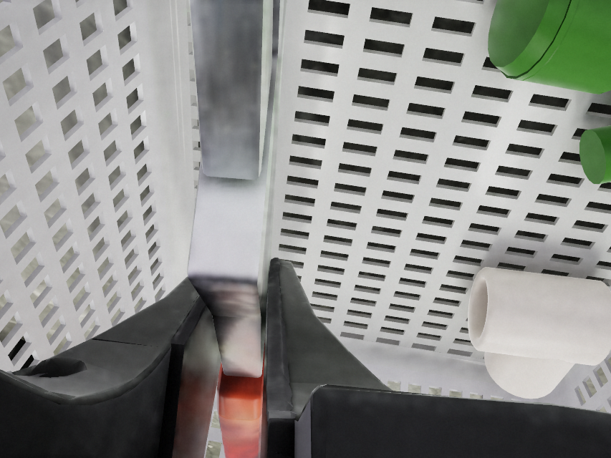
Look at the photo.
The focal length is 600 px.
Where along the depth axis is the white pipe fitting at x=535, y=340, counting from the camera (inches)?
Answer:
Approximately 9.0 inches
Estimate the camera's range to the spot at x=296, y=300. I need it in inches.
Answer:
Approximately 4.5 inches
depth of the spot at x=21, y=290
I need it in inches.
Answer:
Approximately 6.3 inches
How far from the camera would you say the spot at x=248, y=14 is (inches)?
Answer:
Approximately 2.4 inches
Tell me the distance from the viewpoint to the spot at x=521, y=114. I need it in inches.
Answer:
Approximately 7.6 inches
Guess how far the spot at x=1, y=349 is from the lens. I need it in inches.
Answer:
Approximately 6.3 inches
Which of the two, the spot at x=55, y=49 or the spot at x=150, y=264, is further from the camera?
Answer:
The spot at x=150, y=264
